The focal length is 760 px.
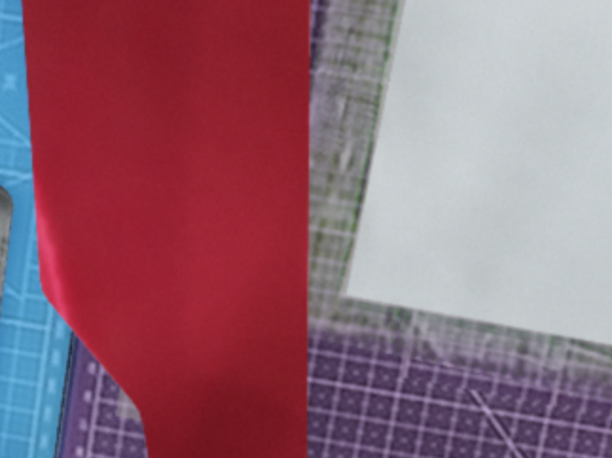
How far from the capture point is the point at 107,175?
188 mm

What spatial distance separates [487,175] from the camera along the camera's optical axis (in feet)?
0.831

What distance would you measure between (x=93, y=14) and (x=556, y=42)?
144 millimetres

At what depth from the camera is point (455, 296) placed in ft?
0.839

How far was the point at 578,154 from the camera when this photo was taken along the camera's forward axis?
0.254 metres

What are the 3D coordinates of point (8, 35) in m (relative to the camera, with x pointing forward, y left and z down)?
(0.244, 0.097, -0.063)

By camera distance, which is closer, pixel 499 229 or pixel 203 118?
pixel 203 118

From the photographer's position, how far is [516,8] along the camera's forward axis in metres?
0.250

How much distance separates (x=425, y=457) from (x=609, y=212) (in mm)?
100

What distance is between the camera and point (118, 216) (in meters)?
0.187

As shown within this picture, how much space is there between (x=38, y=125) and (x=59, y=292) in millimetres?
42

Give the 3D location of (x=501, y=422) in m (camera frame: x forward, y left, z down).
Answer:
(0.262, -0.065, 0.065)

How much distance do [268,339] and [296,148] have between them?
0.048 metres

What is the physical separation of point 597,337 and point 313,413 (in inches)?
3.78

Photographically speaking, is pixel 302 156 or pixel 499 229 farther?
pixel 499 229

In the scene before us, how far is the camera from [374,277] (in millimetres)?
254

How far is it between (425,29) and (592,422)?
0.463 feet

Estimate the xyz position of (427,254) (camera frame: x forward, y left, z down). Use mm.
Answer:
(254, -39, 9)

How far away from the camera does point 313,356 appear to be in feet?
0.842

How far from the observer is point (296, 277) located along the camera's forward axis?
189 millimetres
